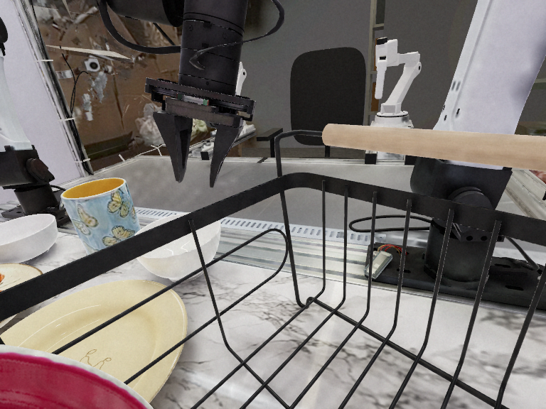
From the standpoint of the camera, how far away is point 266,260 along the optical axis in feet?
1.348

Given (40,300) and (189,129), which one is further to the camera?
(189,129)

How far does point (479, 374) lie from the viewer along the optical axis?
0.234 m

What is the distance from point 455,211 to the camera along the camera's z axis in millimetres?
185

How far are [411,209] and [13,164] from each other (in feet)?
2.278

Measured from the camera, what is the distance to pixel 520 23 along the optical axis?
21.5cm

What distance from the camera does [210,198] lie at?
2.122ft

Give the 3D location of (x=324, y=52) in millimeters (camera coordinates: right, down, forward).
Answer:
(305, -899, 1645)

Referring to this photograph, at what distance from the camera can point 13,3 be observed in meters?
0.720

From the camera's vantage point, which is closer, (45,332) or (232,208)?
(232,208)

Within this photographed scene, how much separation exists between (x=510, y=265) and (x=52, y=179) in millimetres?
832

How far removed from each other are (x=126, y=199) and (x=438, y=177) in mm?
409

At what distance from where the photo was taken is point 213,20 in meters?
0.242

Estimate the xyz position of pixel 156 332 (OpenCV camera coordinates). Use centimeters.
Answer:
(-12.1, 13.2, 28.7)

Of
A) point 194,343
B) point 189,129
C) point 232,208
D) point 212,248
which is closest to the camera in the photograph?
point 232,208

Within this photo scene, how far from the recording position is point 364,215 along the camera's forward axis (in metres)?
0.508

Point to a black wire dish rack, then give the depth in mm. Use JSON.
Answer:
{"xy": [477, 143], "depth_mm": 165}

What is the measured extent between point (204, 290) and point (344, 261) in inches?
7.52
